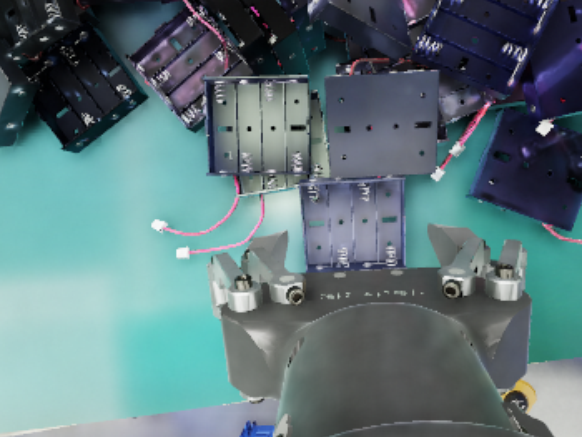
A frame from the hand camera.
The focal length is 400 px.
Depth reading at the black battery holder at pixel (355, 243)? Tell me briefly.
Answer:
25.5 cm from the camera.
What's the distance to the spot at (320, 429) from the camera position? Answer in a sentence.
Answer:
It's 6.2 cm away.
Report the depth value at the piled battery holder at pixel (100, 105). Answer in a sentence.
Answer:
Its depth is about 28.7 cm.
